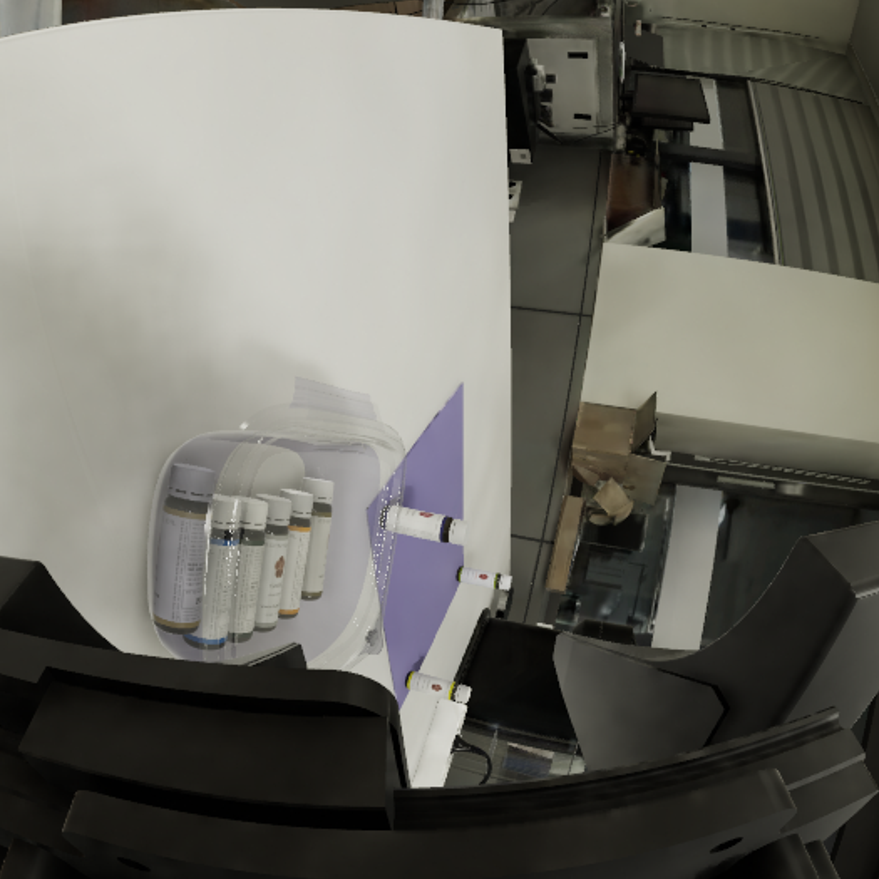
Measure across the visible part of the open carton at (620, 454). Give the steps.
Real span ≈ 38.9 cm
Edges: (613, 406), (629, 513)
Span in the image = sqrt((629 - 613)^2 + (513 - 406)^2) = 108 px
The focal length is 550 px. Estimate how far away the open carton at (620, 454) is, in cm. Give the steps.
Distance from the camera = focal length * real span / span in the image = 550 * 38.9 / 108 = 198.1 cm
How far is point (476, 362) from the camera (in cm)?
73.1
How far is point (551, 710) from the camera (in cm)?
81.6
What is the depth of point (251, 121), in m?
0.248
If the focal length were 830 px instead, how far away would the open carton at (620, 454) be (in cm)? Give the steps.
Distance from the camera = focal length * real span / span in the image = 830 * 38.9 / 108 = 299.0 cm
